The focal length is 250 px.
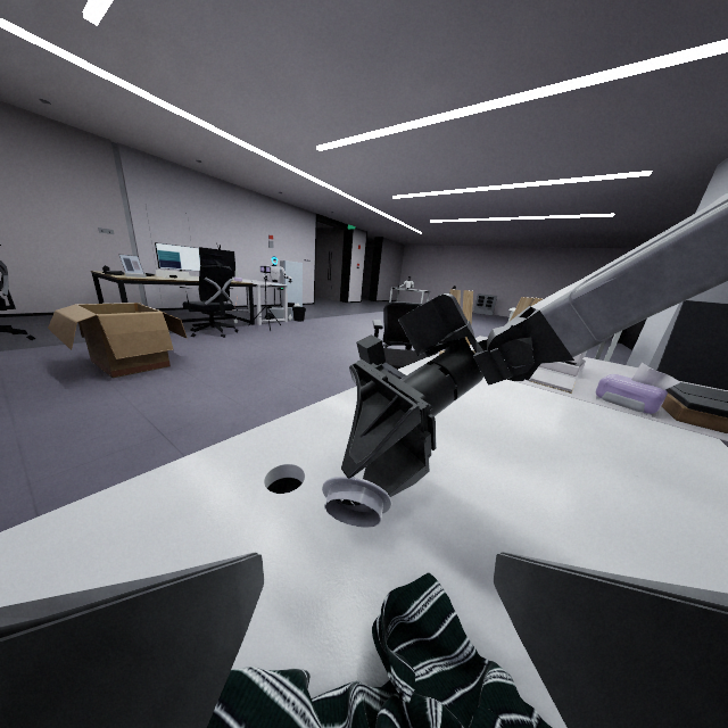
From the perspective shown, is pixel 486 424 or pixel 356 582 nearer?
pixel 356 582

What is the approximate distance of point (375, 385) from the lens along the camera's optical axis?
0.26m

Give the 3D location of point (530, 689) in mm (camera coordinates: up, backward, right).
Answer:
(-230, -178, 118)

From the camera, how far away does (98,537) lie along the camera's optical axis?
246 millimetres

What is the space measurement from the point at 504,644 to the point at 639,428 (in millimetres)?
635

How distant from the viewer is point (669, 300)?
8.08 inches

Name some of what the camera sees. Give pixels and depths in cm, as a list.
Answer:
- shallow brown box (721,424): 58.2 cm
- tissue pack (647,388): 63.7 cm

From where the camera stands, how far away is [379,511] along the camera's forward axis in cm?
19.5

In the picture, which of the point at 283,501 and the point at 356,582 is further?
the point at 283,501

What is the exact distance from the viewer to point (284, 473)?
1.205ft

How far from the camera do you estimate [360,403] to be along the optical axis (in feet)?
0.80

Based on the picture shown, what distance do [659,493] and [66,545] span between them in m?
0.74

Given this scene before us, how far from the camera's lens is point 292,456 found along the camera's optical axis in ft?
1.24

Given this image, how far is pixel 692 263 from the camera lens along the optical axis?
19.5 cm

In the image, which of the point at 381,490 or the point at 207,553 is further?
the point at 207,553

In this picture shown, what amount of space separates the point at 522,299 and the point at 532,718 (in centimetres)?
81.9

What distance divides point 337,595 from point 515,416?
508 mm

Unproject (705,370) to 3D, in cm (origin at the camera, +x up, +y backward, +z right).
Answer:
(-1.8, -73.6, 99.9)
